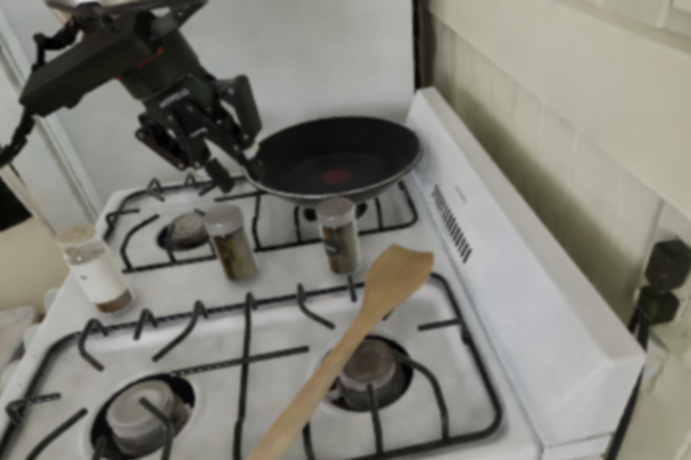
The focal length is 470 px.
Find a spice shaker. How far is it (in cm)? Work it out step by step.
Location: (342, 236)
Edge pixels: (323, 251), (359, 246)
Size in the image = √((359 - 323)² + (251 - 246)²) = 36 px
True size ≈ 4.3 cm
Distance from the camera = focal length · true size / size in the image = 470 · 4.3 / 36 = 56.1 cm
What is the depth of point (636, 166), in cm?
37.4
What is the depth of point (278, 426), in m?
0.380
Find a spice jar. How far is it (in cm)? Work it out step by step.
Location: (93, 278)
Edge pixels: (70, 226), (119, 311)
Size in the image = √((119 - 70)² + (311 - 226)²) = 98 px
True size ≈ 11.1 cm
Distance from the camera = focal length · true size / size in the image = 470 · 11.1 / 98 = 53.2 cm
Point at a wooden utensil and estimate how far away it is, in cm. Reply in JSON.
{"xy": [379, 296], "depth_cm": 49.9}
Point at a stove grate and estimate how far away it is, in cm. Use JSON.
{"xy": [444, 439], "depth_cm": 40.8}
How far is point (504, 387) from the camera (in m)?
0.446
